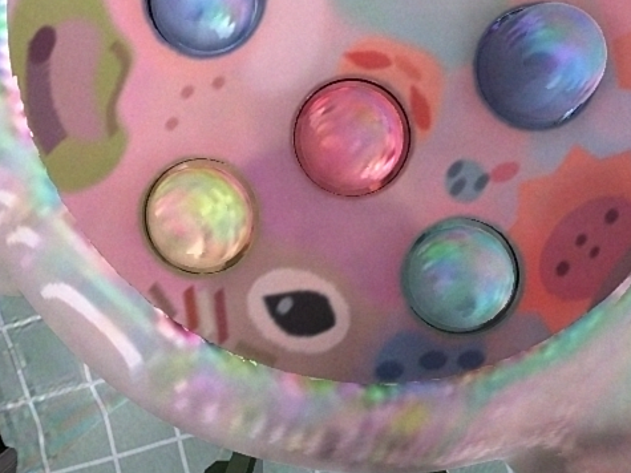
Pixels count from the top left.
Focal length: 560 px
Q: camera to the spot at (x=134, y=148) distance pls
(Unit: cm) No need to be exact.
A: Close to 11 centimetres.
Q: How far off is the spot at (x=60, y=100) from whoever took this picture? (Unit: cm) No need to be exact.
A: 11 centimetres or so.
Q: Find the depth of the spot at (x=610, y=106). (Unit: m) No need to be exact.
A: It's 0.11 metres away.
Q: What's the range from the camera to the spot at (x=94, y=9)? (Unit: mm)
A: The depth is 109 millimetres.
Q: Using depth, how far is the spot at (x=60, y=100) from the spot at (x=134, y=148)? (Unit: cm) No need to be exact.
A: It's about 2 centimetres.
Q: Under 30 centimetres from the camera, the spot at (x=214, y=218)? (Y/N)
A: Y.
